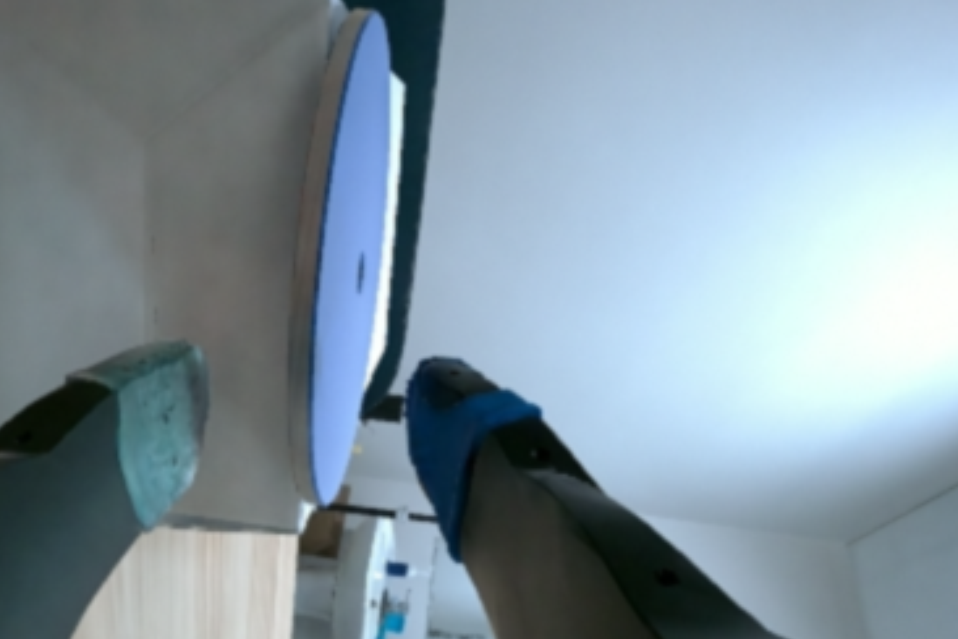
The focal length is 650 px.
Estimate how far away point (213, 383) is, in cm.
14.4
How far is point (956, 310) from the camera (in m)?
1.471
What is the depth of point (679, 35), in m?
1.056
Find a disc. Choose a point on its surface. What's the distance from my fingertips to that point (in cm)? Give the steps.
Where the fingertips would meet: at (312, 350), depth ~ 12.5 cm
Disc: at (320, 284), depth ~ 10.5 cm
Ahead = object depth - fingertip depth = 10.5 - 12.5 = -2.0 cm
Right of the fingertips ~ 0.4 cm
Down from the fingertips ~ -1.0 cm
Distance = sqrt(ahead**2 + right**2 + down**2) = sqrt((-2.0)**2 + 0.4**2 + (-1.0)**2) = 2.3 cm
